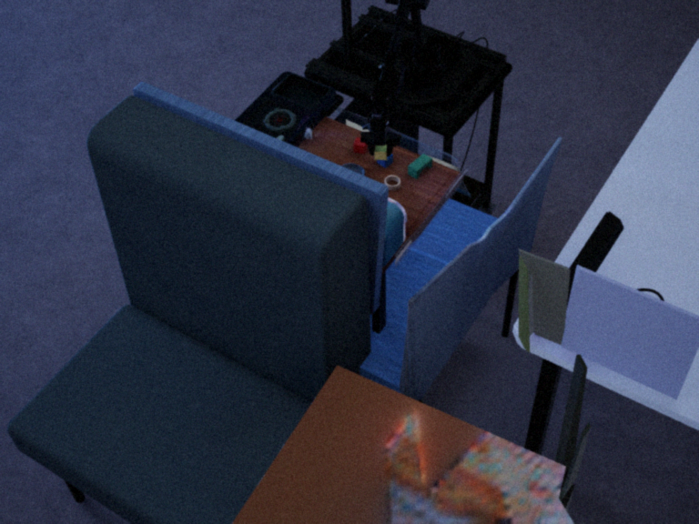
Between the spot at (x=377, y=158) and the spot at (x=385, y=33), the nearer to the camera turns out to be the spot at (x=377, y=158).
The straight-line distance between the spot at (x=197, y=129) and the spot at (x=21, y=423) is 3 feet.
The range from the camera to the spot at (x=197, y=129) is 7 feet.
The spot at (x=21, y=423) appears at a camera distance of 8 feet.
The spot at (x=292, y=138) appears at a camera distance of 8 feet.
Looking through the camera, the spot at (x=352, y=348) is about 8 feet away.
